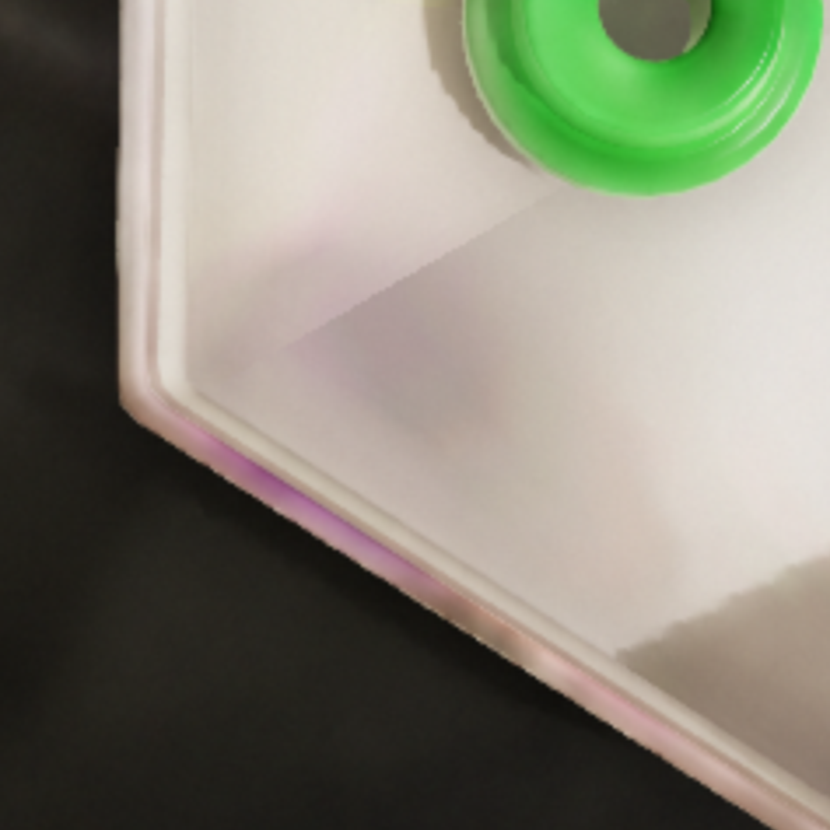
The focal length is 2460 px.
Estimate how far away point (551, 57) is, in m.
0.215
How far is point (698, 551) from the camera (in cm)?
23.0
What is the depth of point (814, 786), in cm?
23.1
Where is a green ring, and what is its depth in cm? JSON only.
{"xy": [534, 5], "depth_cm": 21.5}
